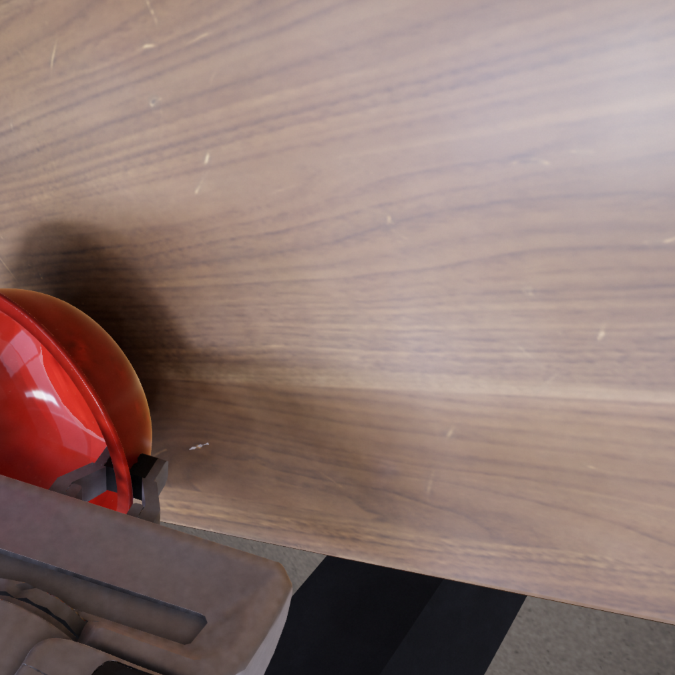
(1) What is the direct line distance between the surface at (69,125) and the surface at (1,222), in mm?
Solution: 103
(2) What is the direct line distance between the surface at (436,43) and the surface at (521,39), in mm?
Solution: 31
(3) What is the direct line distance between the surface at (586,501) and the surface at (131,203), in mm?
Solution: 256
